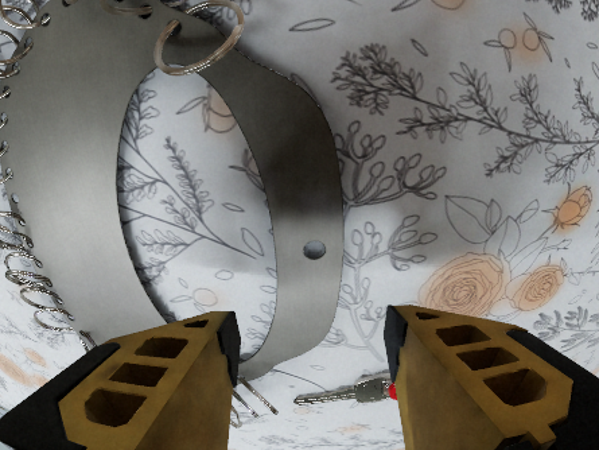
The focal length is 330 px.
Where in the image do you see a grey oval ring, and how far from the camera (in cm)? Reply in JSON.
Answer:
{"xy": [70, 108], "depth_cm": 7.6}

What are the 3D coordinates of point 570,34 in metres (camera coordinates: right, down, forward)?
(0.084, -0.058, 0.067)

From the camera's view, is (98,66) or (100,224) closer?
(98,66)

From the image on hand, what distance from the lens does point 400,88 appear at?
80 mm

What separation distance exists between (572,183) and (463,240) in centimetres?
4.9

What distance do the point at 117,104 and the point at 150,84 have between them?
0.01m

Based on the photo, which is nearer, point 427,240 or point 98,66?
point 98,66

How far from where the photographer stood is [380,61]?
0.250 feet

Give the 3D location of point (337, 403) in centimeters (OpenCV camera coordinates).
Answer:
(1.9, 9.1, 15.4)

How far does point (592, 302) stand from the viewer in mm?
126

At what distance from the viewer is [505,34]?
70 mm

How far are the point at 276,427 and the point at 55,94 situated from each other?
0.19 m

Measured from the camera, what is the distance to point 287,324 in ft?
0.39

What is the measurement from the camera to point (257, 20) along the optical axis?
0.07m

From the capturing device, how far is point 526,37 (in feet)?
0.23

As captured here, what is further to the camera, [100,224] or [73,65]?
[100,224]

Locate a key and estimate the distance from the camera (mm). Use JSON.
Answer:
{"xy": [372, 383], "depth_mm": 139}

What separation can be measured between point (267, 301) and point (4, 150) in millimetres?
108

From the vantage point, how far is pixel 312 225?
9.7cm
